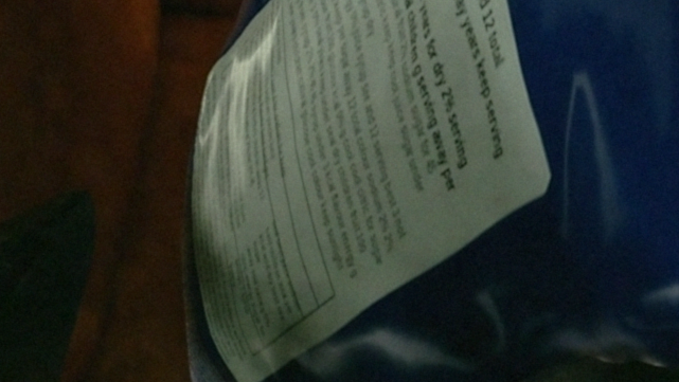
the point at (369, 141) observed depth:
7.8 centimetres
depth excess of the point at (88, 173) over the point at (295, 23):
18.5 centimetres
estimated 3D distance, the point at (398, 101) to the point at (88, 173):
23.0 centimetres
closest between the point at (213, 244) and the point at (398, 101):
the point at (398, 101)
